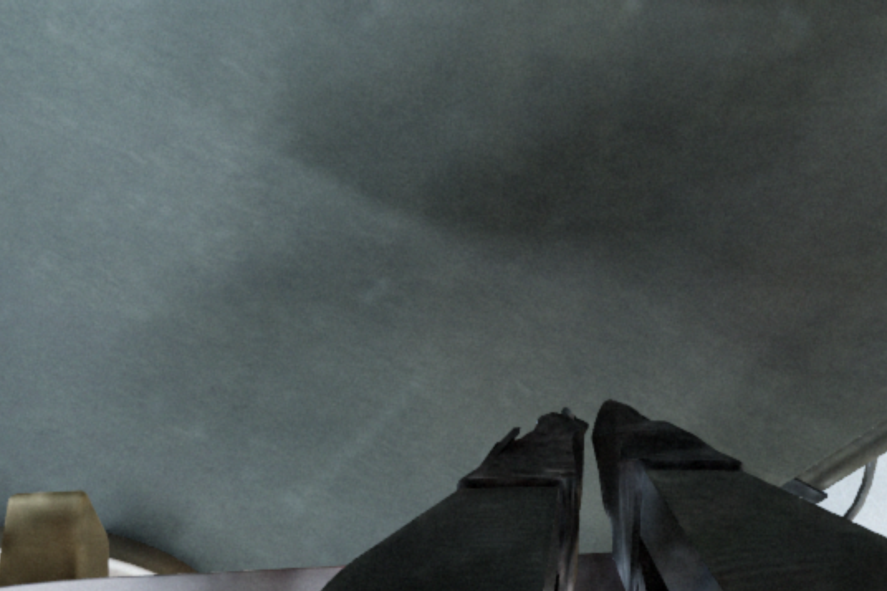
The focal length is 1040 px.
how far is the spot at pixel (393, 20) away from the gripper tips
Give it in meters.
0.141
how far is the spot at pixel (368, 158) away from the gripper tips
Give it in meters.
0.151
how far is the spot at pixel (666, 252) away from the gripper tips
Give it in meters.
0.163
